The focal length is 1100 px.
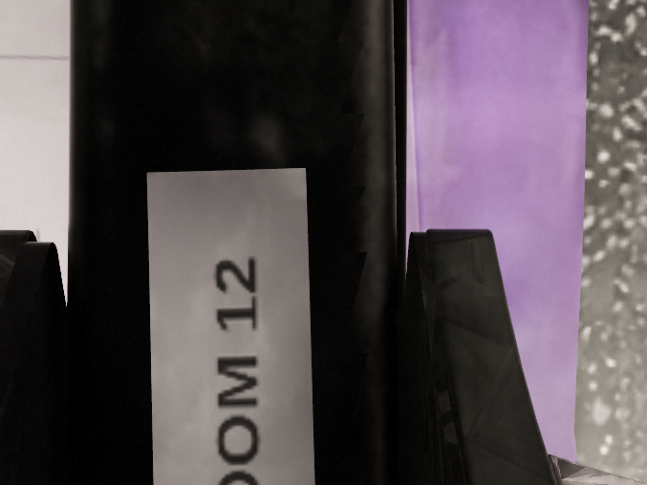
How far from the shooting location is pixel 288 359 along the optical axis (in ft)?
0.28

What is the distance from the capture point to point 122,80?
83 mm

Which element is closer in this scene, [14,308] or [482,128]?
[14,308]

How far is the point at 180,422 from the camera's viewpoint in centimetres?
8.4

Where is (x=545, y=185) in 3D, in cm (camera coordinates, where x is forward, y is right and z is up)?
(18.2, 3.6, 0.9)

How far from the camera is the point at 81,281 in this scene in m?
0.08

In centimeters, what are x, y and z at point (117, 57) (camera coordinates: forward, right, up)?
(8.3, -1.6, 1.4)

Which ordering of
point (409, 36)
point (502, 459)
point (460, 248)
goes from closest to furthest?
1. point (502, 459)
2. point (460, 248)
3. point (409, 36)

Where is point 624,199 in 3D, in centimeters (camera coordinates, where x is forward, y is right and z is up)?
(18.5, 5.0, 0.7)

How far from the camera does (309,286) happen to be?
0.08 m

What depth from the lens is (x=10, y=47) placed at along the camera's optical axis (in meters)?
0.17

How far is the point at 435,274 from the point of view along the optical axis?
0.09 meters

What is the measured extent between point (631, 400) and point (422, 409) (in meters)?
0.12

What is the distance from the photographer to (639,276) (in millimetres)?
187

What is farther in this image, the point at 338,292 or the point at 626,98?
the point at 626,98

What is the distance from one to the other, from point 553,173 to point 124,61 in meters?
0.11

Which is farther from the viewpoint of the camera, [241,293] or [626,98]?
[626,98]

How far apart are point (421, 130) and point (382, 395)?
0.327 ft

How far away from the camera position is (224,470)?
0.08 meters

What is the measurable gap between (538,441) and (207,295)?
28mm

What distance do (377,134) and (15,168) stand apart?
106 millimetres

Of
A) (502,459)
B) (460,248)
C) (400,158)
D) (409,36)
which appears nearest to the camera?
(502,459)
